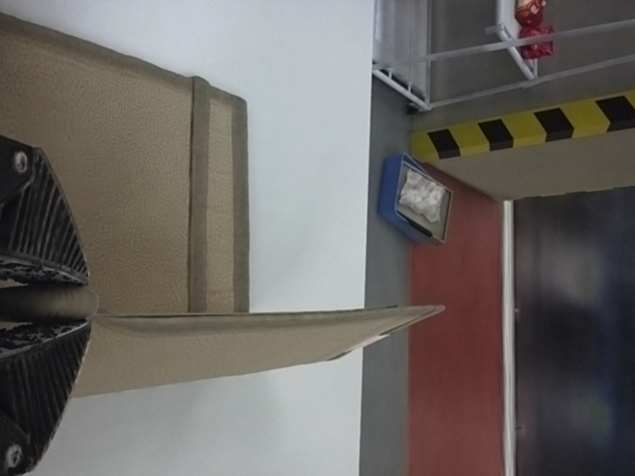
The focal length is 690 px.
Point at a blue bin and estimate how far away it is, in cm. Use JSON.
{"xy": [395, 194], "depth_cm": 216.5}
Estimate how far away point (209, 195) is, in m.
0.47
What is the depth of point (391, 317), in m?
0.37
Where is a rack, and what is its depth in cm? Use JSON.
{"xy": [404, 61], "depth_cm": 199.2}
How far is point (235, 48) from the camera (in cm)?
51.2
